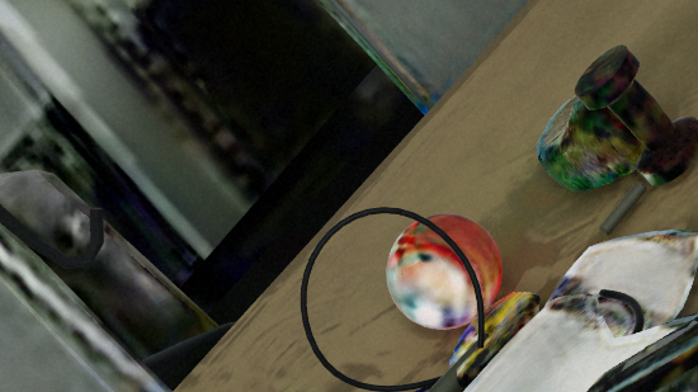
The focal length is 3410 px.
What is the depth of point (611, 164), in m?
2.07
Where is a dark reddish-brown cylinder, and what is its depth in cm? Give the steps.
Location: (688, 140)
Opposite edges: (589, 66), (689, 167)
Span in pixels = sqrt((689 - 589)^2 + (167 - 66)^2) = 142 px
Real span ≈ 8.5 cm
Distance from the camera = focal length * real span / span in pixels = 3410 * 8.5 / 142 = 204.1 cm
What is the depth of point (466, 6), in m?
2.64
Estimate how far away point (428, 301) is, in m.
2.05
